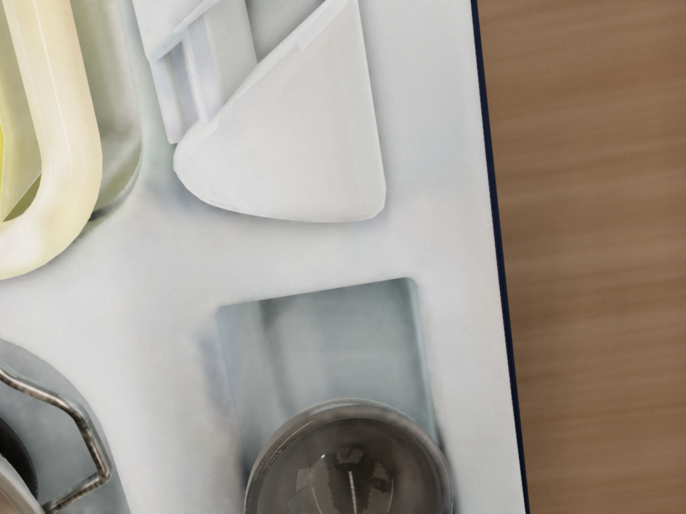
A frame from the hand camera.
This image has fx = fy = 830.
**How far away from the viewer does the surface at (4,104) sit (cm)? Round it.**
It's about 12 cm away.

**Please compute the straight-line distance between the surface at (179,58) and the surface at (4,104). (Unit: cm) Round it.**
Straight line: 3 cm.

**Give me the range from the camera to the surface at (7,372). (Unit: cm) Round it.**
That's 16 cm.

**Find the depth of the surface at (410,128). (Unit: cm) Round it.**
The surface at (410,128) sits about 12 cm away.

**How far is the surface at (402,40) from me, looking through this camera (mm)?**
Approximately 119 mm.

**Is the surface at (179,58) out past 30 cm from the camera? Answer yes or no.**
No.

